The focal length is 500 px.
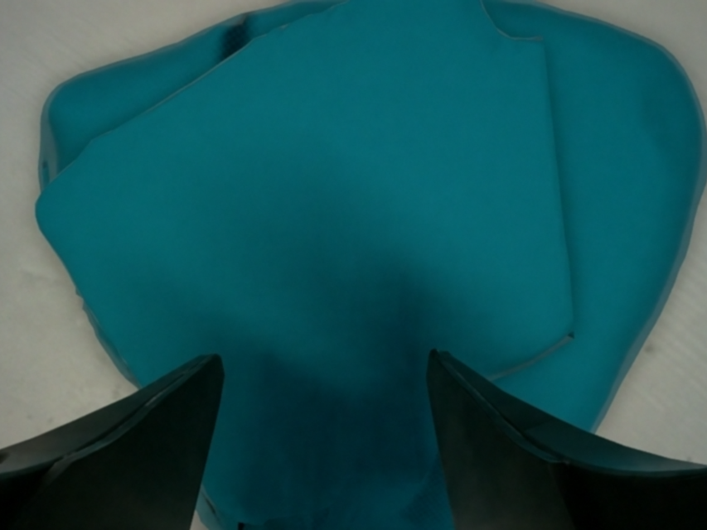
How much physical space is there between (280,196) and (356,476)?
0.385ft

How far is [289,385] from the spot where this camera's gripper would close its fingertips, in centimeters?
6.6

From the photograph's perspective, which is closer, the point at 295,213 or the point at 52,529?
the point at 52,529

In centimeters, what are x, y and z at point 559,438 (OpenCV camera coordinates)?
(3.2, 2.7, 7.9)

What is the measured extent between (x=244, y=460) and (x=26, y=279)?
0.387ft

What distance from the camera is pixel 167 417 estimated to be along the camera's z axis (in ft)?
0.338

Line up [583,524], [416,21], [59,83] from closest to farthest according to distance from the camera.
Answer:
1. [583,524]
2. [416,21]
3. [59,83]

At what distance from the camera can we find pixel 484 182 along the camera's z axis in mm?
189

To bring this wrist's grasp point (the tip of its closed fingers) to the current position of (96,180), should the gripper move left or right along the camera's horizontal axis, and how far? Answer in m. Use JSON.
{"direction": "left", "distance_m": 0.091}

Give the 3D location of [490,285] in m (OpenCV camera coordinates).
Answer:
(0.052, 0.008, 0.191)

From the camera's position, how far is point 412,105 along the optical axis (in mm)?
184

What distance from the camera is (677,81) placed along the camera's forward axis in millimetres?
197

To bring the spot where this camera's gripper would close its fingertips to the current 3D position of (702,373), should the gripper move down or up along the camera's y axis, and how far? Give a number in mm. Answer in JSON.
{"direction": "down", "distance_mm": 22}

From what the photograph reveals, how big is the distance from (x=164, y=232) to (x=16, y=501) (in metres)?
0.142

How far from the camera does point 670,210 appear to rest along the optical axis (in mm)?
200

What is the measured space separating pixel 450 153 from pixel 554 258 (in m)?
0.057

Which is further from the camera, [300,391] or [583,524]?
[300,391]

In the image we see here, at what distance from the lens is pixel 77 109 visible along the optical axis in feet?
0.648

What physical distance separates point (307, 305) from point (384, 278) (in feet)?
0.103

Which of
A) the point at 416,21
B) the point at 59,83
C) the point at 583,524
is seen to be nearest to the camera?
the point at 583,524

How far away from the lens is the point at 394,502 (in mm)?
206

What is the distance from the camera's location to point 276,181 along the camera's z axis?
0.189 metres

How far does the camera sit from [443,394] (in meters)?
0.126

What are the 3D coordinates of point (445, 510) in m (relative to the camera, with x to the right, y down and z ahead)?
(0.038, 0.101, 0.206)

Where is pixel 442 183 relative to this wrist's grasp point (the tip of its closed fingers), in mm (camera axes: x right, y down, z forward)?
(41, -54, 48)

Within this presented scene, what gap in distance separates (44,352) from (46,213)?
2.39 inches
